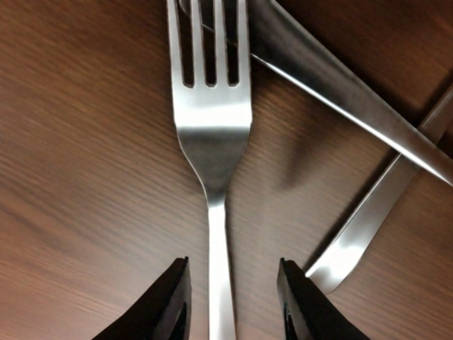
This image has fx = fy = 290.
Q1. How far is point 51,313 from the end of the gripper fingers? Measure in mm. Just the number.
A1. 107

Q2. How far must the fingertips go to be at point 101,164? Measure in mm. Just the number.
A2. 64

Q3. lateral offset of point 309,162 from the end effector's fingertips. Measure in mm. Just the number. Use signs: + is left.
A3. -28

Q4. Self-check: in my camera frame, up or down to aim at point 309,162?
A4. up

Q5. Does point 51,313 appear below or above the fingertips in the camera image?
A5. Below

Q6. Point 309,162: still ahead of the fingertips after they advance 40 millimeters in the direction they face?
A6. No

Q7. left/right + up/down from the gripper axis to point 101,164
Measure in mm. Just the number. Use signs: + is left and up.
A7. [51, 29]

